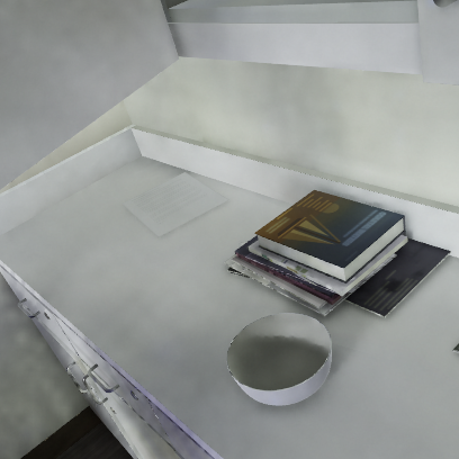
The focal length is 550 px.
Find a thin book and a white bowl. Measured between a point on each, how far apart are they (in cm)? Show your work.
Thin book: pixel (303, 271), depth ≈ 105.7 cm
White bowl: pixel (262, 362), depth ≈ 94.1 cm
Difference across the image ≈ 17.6 cm
Depth difference = 105.7 - 94.1 = 11.6 cm
Distance = sqrt(difference across the image^2 + depth difference^2) = sqrt(17.6^2 + 11.6^2) = 21.1 cm
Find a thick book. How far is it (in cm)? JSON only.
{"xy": [335, 232], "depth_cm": 107.4}
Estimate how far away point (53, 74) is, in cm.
61.9
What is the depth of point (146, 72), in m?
0.76
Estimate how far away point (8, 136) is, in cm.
57.4
